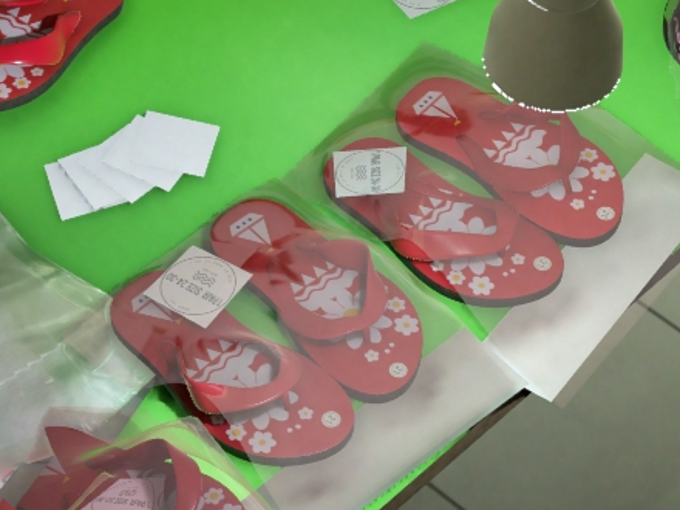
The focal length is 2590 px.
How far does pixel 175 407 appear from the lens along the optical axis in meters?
1.54

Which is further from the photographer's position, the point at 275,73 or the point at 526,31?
the point at 275,73

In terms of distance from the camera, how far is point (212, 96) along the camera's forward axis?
5.566ft

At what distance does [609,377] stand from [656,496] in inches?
5.51

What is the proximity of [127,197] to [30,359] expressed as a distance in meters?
0.15

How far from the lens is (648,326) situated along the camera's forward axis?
8.251 ft

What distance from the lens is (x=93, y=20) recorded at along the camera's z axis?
1714 mm

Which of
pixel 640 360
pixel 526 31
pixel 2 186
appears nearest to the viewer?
pixel 526 31

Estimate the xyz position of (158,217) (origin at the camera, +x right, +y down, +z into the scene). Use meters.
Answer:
(-0.115, -0.024, 1.630)

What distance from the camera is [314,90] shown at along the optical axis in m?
1.70

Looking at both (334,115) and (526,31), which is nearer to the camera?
(526,31)

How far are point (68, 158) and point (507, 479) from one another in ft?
2.81

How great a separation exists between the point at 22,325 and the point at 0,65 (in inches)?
8.46

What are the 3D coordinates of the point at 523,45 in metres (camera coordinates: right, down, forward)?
(0.076, -0.087, 1.072)

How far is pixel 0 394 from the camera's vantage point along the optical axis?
149.9 centimetres

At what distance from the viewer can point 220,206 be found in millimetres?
1637

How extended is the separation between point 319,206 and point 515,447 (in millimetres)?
829

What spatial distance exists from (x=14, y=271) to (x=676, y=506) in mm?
977

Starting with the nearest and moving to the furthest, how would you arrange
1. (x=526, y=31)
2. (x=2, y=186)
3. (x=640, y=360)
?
1. (x=526, y=31)
2. (x=2, y=186)
3. (x=640, y=360)

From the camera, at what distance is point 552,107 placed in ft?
3.56

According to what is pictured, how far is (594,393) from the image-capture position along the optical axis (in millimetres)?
2463

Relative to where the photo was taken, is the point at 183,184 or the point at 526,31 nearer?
the point at 526,31

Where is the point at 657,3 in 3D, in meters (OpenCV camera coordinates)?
(0.216, -0.171, 1.760)
